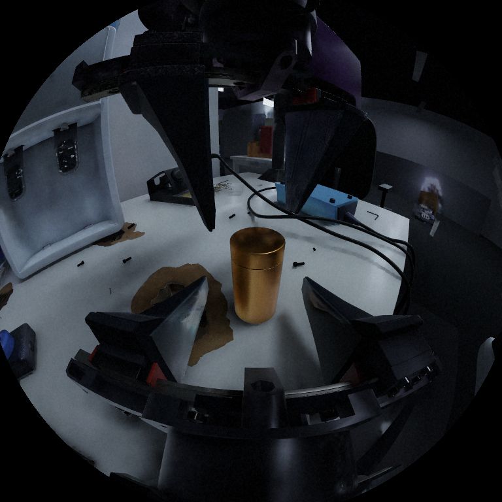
The separation between the fingertips and pixel (394, 275) measures 17.4 centimeters.
Measured along the approach axis, the fingertips are short of pixel (108, 211) by 14.8 centimeters.
Along the tool axis, pixel (131, 295) sits beyond the tool tip by 0.8 centimeters.
Relative to the jaws, the side-to-side position of pixel (108, 211) is 25.4 centimeters left.
Horizontally, pixel (131, 295) is offset from the gripper to the left.
